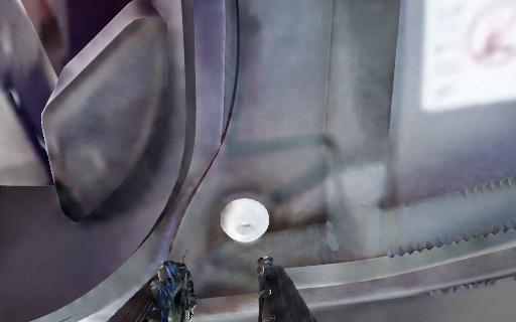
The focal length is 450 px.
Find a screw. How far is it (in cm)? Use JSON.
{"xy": [247, 222], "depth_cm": 10.4}
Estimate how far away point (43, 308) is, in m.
0.118
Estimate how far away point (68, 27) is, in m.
0.212
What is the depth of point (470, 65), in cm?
8.6
